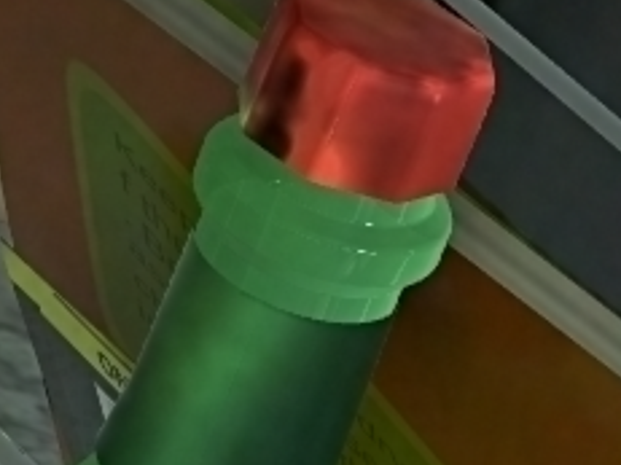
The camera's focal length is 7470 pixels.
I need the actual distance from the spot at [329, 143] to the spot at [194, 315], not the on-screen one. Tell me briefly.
Close to 28 mm.

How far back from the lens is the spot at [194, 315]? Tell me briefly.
803 mm or so.

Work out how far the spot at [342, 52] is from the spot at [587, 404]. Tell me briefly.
Estimated: 48 mm.

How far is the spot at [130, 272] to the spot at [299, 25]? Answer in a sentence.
It comes to 93 mm.

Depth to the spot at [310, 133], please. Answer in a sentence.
It's 789 mm away.

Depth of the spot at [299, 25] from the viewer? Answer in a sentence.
The camera is 789 mm from the spot at [299, 25].

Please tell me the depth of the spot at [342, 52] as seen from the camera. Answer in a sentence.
I'd say 786 mm.

